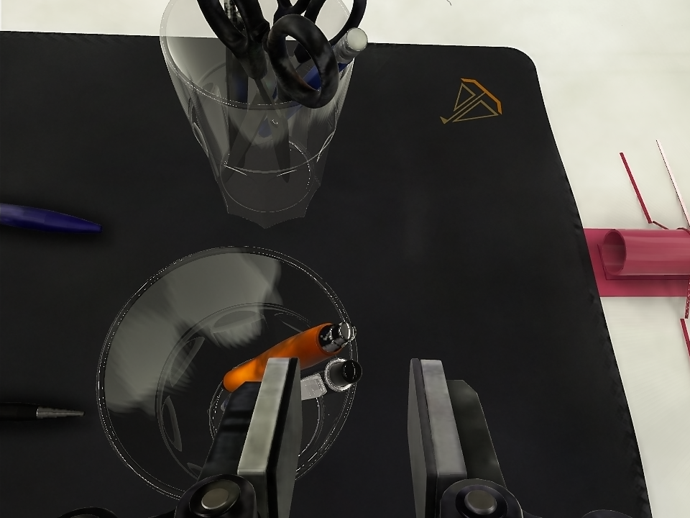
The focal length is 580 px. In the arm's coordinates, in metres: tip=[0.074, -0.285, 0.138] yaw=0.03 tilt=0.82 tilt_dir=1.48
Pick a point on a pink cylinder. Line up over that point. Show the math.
Pink cylinder: pixel (688, 261)
Where the gripper would land: (340, 419)
Offset right in the image ~ 0.202 m
Offset up in the image ~ 0.104 m
Image right, in the arm's axes = (cos(yaw), sin(yaw)) = (cos(0.03), sin(0.03)) = (1.000, 0.030)
Image up, in the arm's axes = (-sin(yaw), cos(yaw)) = (-0.030, 1.000)
Move = offset right * image right + offset up * image up = 0.202 * (1.000, 0.030) + 0.104 * (-0.030, 1.000) = (0.199, 0.110) m
New position = tip + move = (0.074, -0.285) + (0.199, 0.110) = (0.273, -0.175) m
Distance to move = sqrt(0.199**2 + 0.110**2) = 0.227 m
Lined up already (within 0.02 m)? 0.227 >= 0.02, so no
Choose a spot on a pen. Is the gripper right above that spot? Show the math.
Pen: pixel (323, 375)
Where the gripper would land: (340, 419)
Offset right in the image ~ -0.006 m
Offset up in the image ~ 0.011 m
Image right, in the arm's axes = (cos(yaw), sin(yaw)) = (cos(0.03), sin(0.03)) = (1.000, 0.030)
Image up, in the arm's axes = (-sin(yaw), cos(yaw)) = (-0.030, 1.000)
Move = offset right * image right + offset up * image up = -0.006 * (1.000, 0.030) + 0.011 * (-0.030, 1.000) = (-0.006, 0.011) m
New position = tip + move = (0.074, -0.285) + (-0.006, 0.011) = (0.068, -0.274) m
Distance to move = sqrt((-0.006)**2 + 0.011**2) = 0.013 m
Lined up (within 0.02 m)? 0.013 < 0.02, so yes
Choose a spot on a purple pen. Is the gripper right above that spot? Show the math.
Purple pen: pixel (36, 219)
Where the gripper would land: (340, 419)
Offset right in the image ~ -0.152 m
Offset up in the image ~ 0.114 m
Image right, in the arm's axes = (cos(yaw), sin(yaw)) = (cos(0.03), sin(0.03)) = (1.000, 0.030)
Image up, in the arm's axes = (-sin(yaw), cos(yaw)) = (-0.030, 1.000)
Move = offset right * image right + offset up * image up = -0.152 * (1.000, 0.030) + 0.114 * (-0.030, 1.000) = (-0.155, 0.109) m
New position = tip + move = (0.074, -0.285) + (-0.155, 0.109) = (-0.081, -0.176) m
Distance to move = sqrt((-0.155)**2 + 0.109**2) = 0.189 m
Lined up (within 0.02 m)? 0.189 >= 0.02, so no
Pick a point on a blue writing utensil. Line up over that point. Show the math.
Blue writing utensil: pixel (349, 40)
Where the gripper would land: (340, 419)
Offset right in the image ~ -0.003 m
Offset up in the image ~ 0.106 m
Image right, in the arm's axes = (cos(yaw), sin(yaw)) = (cos(0.03), sin(0.03)) = (1.000, 0.030)
Image up, in the arm's axes = (-sin(yaw), cos(yaw)) = (-0.030, 1.000)
Move = offset right * image right + offset up * image up = -0.003 * (1.000, 0.030) + 0.106 * (-0.030, 1.000) = (-0.006, 0.106) m
New position = tip + move = (0.074, -0.285) + (-0.006, 0.106) = (0.068, -0.179) m
Distance to move = sqrt((-0.006)**2 + 0.106**2) = 0.106 m
Lined up already (within 0.02 m)? 0.106 >= 0.02, so no
